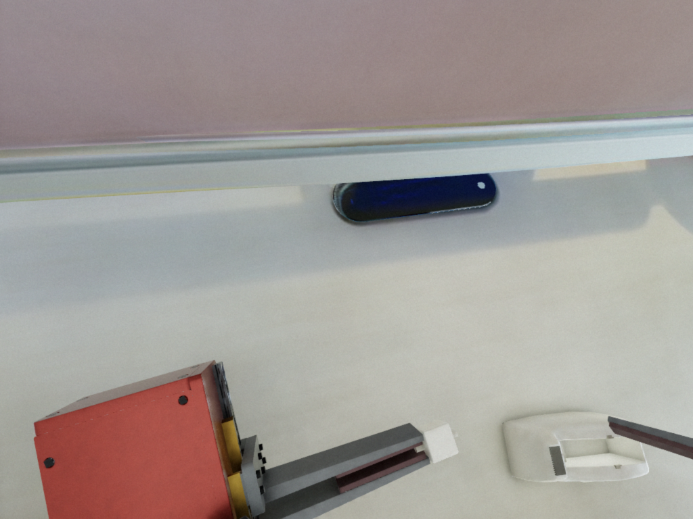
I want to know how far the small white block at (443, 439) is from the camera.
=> 19.8 centimeters
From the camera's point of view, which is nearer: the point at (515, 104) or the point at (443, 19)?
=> the point at (443, 19)
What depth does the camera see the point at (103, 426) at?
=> 15.7 centimeters
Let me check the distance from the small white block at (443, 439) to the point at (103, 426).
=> 17.8 centimeters
